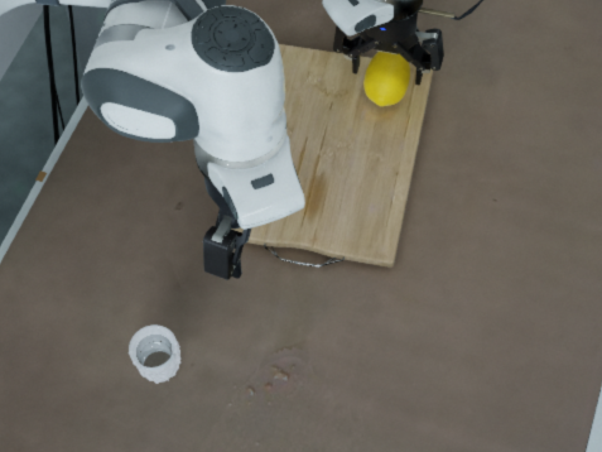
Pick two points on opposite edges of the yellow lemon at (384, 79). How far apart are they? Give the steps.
Physical size ≈ 6.2 cm
Opposite edges: (365, 75), (408, 84)
Apparent size = √((408 − 365)² + (84 − 75)²) = 44 px
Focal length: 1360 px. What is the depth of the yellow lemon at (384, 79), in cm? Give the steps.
Depth = focal length × physical size / apparent size = 1360 × 6.2 / 44 = 191.6 cm
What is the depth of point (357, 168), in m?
1.860
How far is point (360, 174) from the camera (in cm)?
185.4
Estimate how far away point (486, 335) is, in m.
1.720
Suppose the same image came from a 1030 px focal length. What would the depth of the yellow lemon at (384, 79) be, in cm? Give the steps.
Depth = focal length × physical size / apparent size = 1030 × 6.2 / 44 = 145.1 cm
